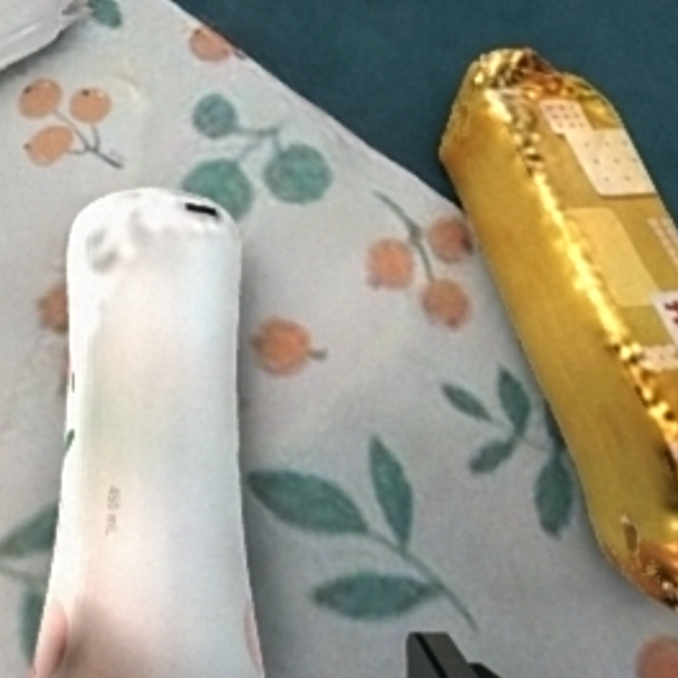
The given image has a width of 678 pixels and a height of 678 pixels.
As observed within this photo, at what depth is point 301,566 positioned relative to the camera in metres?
0.267

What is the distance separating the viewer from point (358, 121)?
1.073 ft

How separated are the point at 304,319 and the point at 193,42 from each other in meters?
0.150

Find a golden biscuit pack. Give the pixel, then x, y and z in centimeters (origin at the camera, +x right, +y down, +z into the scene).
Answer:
(545, 209), at (7.1, -5.0, 26.8)

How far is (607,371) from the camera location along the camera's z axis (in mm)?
260

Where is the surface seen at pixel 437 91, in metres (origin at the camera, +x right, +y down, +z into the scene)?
(0.047, -0.125, 0.341)

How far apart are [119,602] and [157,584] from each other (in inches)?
0.44

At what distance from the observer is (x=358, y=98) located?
1.085 feet

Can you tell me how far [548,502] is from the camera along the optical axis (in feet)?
0.973

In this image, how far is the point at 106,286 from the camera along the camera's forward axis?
217 mm

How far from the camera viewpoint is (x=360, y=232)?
12.16 inches

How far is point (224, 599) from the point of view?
20.9 cm

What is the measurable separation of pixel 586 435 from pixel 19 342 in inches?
8.46

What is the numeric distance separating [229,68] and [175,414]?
7.33 inches

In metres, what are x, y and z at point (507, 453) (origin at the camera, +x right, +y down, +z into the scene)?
(0.059, 0.039, 0.298)
